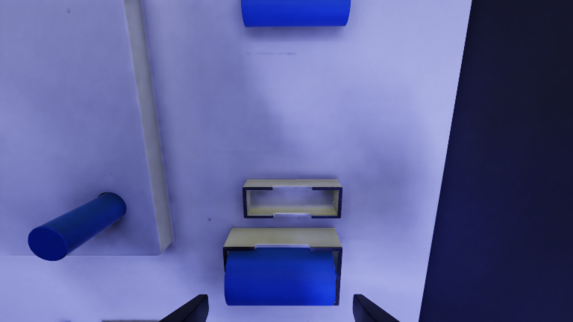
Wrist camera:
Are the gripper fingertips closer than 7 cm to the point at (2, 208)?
no
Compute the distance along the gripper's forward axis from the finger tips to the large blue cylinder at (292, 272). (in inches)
0.3 in
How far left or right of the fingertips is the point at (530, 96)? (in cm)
right by 14.2 cm
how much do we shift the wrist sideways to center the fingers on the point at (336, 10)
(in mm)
right by 25 mm
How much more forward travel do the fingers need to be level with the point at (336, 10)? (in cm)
1.8 cm
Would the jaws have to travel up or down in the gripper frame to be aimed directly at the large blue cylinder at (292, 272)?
up
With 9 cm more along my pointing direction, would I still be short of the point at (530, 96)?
no
